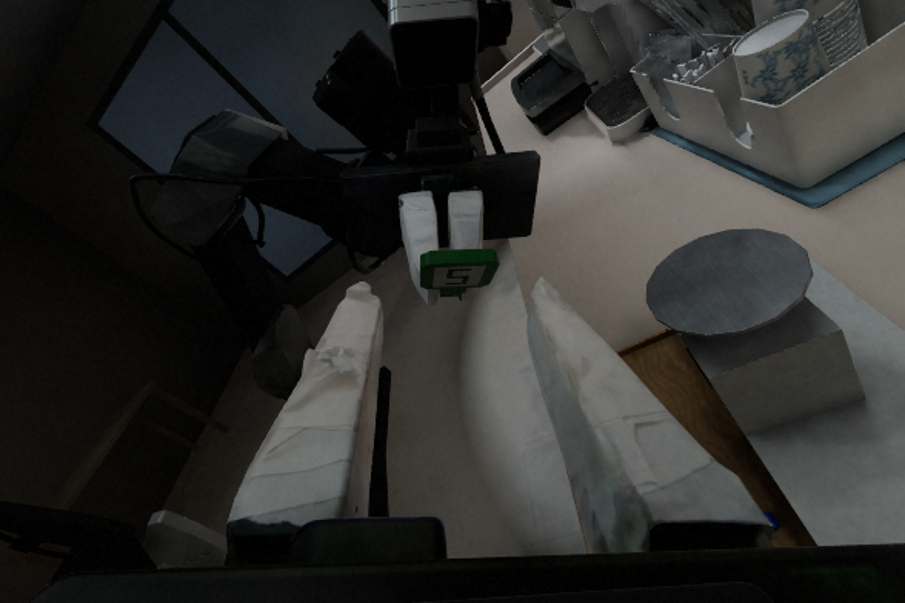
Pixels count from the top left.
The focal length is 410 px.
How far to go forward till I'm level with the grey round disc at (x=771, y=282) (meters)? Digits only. 0.064
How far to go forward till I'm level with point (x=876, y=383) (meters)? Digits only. 0.056
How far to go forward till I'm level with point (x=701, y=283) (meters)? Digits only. 0.086
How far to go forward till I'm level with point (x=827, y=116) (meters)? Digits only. 0.264
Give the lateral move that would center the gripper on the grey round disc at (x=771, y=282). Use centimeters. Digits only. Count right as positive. +17.3
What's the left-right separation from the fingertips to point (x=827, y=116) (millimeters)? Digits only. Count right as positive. +351
